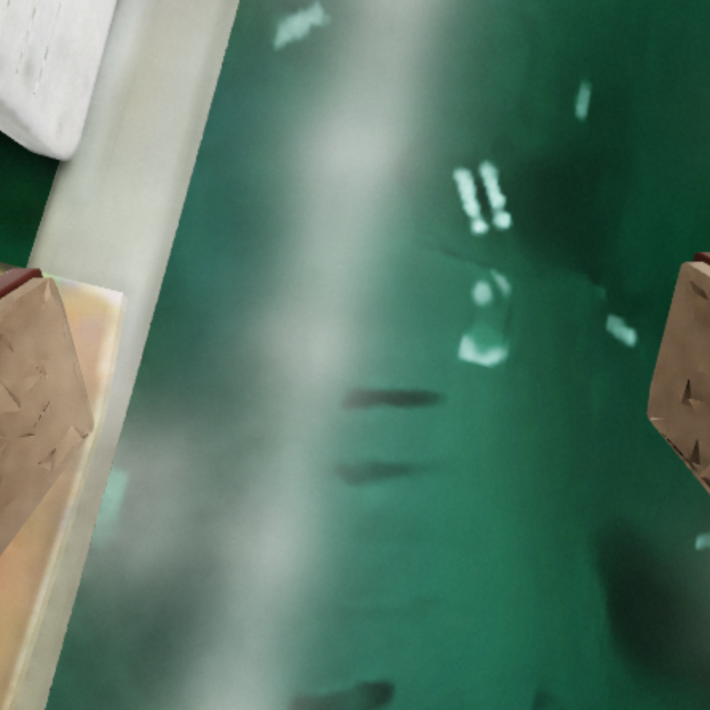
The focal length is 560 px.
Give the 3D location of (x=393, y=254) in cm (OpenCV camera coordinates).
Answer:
(1.5, -4.0, 21.9)

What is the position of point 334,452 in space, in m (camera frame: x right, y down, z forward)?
(-0.008, 0.036, 0.210)

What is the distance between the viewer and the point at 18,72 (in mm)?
138

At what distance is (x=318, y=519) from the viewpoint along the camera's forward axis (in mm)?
207

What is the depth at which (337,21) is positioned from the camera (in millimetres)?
216

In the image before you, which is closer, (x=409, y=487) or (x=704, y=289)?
(x=704, y=289)

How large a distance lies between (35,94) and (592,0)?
0.795ft

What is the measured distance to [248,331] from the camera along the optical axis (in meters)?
0.202

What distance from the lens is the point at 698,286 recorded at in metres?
0.063

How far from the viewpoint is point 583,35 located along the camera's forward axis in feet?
0.821

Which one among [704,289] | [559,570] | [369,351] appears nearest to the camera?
[704,289]

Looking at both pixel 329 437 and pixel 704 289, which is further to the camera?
pixel 329 437

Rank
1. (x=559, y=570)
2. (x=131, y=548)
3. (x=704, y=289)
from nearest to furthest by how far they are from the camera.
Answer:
1. (x=704, y=289)
2. (x=131, y=548)
3. (x=559, y=570)

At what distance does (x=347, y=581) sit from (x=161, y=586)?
0.213ft

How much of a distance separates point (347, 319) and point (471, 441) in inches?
2.79

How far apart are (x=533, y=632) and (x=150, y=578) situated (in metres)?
0.152

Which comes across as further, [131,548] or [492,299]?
[492,299]

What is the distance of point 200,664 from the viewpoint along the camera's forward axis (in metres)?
0.194

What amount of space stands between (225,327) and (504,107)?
0.500 ft

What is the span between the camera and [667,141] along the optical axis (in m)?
0.262

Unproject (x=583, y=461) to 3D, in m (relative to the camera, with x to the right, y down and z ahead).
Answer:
(0.098, 0.046, 0.241)

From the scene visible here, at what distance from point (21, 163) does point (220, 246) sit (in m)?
0.070

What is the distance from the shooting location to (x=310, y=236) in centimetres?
21.0
